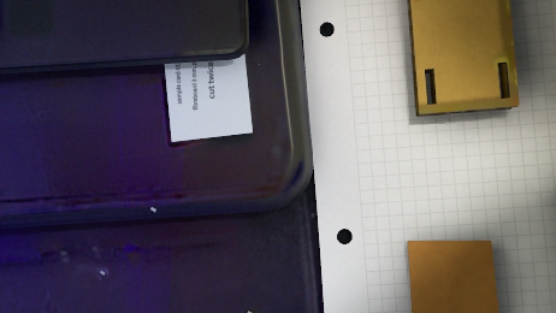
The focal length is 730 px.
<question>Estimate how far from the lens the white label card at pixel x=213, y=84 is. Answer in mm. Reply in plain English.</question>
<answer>268 mm.</answer>
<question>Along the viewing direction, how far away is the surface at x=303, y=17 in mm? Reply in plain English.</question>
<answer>284 mm, roughly.</answer>
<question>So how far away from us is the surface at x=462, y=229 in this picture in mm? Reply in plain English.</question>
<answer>Its depth is about 272 mm.</answer>
